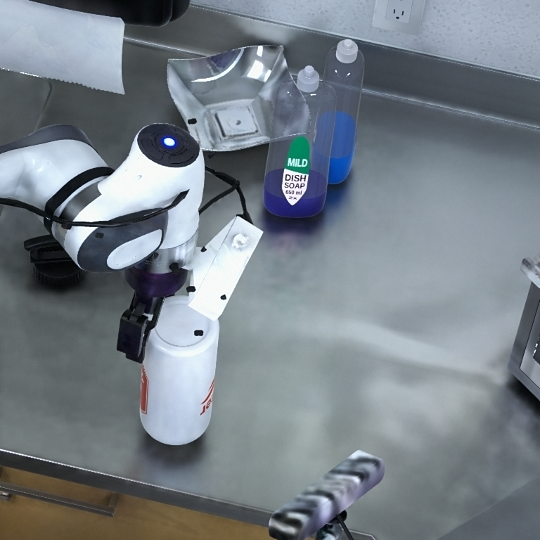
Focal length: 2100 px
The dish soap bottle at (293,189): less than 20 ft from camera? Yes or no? yes
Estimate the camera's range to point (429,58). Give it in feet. 9.9 ft
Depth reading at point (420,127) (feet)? 10.0 ft
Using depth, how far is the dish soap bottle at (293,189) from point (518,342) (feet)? 1.3 ft
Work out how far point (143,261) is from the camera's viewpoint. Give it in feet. 7.8 ft
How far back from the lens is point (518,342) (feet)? 8.9 ft
